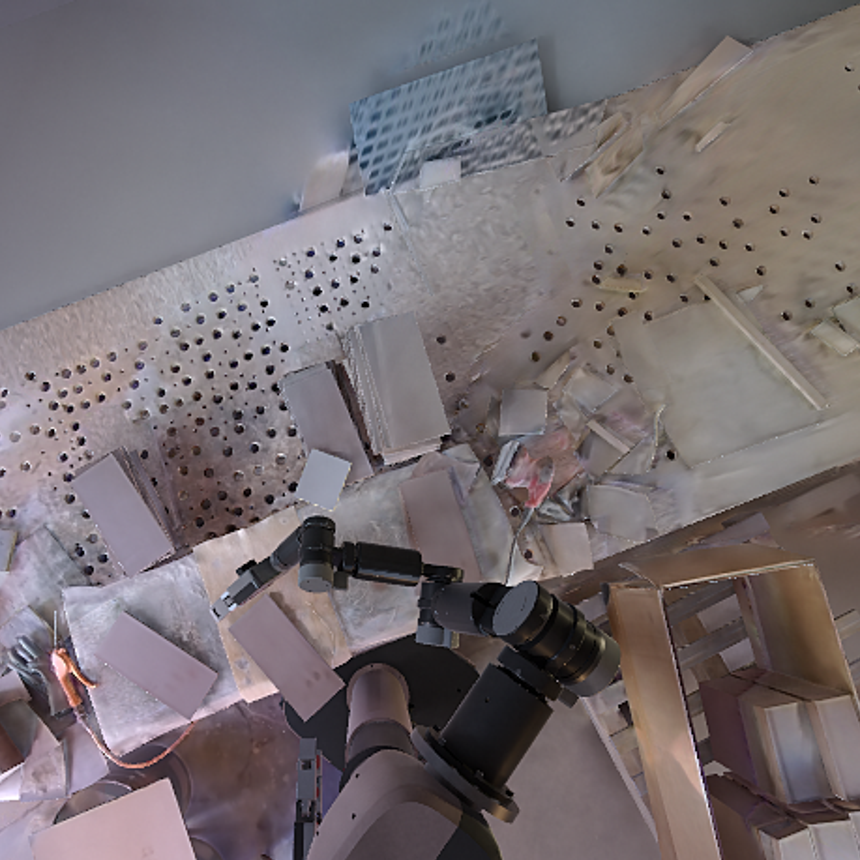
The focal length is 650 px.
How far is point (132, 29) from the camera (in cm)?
183.9
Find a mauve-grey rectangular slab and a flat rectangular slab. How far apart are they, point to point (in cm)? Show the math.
Mauve-grey rectangular slab: pixel (133, 656), depth ≈ 150.0 cm
Flat rectangular slab: pixel (117, 493), depth ≈ 152.2 cm
Offset across the image ≈ 38.0 cm
Depth offset = 152.2 − 150.0 = 2.2 cm
Distance = √(offset across the image² + depth offset²) = √(38.0² + 2.2²) = 38.1 cm
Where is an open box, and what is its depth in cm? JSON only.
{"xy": [789, 602], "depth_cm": 183.2}
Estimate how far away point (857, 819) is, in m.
1.61
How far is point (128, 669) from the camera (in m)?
1.50
